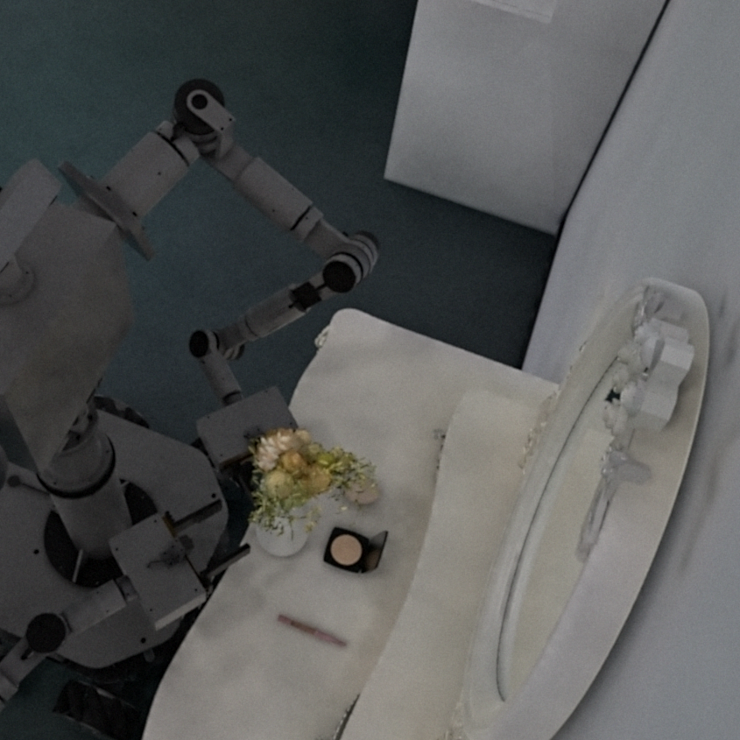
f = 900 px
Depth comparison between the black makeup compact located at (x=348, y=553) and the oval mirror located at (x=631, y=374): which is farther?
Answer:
black makeup compact
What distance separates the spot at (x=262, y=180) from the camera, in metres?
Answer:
1.40
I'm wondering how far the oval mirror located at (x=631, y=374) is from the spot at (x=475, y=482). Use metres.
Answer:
0.75
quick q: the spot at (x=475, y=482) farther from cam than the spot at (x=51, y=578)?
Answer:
Nope
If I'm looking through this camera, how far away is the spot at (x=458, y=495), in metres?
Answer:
1.53
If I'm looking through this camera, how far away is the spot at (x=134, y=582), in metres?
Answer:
1.29
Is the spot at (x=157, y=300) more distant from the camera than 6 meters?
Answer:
Nope
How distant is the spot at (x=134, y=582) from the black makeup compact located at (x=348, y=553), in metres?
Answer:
0.39
